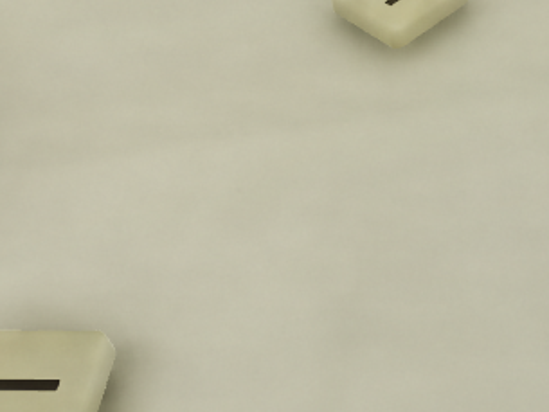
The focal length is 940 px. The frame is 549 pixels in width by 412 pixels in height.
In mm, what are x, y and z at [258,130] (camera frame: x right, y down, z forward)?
(-3, -13, 165)

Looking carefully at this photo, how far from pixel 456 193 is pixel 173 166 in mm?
49

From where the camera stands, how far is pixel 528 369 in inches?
4.80

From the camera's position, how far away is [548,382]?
12.0 cm

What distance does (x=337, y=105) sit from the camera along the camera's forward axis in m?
0.165

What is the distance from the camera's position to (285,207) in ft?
0.497

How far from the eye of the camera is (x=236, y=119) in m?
0.168

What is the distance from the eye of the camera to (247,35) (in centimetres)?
18.4

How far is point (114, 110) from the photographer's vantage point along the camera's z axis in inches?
6.96

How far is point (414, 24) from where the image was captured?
0.169 metres

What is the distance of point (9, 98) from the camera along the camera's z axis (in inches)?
7.31

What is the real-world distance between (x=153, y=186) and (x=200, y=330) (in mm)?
32

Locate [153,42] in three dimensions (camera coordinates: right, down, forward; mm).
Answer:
(-23, -31, 188)

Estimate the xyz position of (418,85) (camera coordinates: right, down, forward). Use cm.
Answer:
(2.5, -2.1, 16.4)
